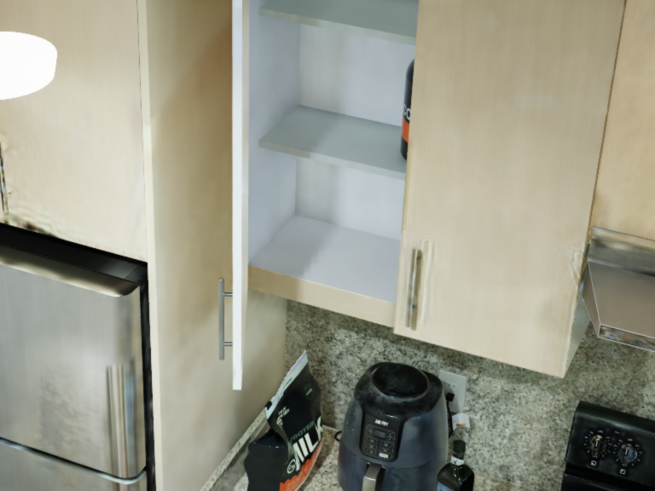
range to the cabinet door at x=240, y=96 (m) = 2.44
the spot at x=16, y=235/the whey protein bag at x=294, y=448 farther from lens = whey protein bag at x=294, y=448
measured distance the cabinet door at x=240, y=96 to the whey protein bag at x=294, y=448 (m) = 1.20
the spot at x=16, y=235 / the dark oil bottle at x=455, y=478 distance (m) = 1.19
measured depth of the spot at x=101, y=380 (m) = 2.79
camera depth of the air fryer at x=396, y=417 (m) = 3.17
